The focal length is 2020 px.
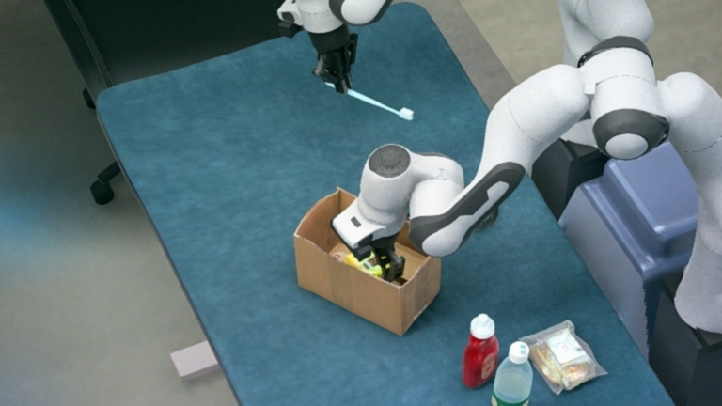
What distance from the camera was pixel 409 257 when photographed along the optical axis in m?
3.724

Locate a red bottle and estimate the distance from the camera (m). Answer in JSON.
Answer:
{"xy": [486, 360], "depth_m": 3.579}

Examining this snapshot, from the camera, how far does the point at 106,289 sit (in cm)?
473.0

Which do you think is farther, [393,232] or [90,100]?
[90,100]

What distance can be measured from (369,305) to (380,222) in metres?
0.233

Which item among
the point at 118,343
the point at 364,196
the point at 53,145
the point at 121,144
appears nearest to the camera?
the point at 364,196

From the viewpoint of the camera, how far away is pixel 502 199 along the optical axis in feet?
11.056

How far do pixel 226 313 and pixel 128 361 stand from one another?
2.990 ft

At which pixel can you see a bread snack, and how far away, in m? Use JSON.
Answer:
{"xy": [557, 353], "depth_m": 3.627}

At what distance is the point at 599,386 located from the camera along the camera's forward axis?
3637 millimetres

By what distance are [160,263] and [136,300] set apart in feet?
0.389

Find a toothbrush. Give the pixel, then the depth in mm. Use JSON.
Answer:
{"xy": [403, 115], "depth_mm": 3807}

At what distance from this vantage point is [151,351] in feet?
15.141

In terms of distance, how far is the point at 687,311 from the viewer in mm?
3696

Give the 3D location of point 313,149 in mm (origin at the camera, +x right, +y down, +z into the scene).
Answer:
(-94, -105, 4003)

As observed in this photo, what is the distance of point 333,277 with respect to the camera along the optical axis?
3.690 metres

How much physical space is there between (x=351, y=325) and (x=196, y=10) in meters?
1.213

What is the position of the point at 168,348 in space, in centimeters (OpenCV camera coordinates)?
(-43.9, 33.2, 462.2)

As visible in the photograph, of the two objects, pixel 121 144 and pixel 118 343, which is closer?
pixel 121 144

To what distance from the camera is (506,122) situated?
3.307 m
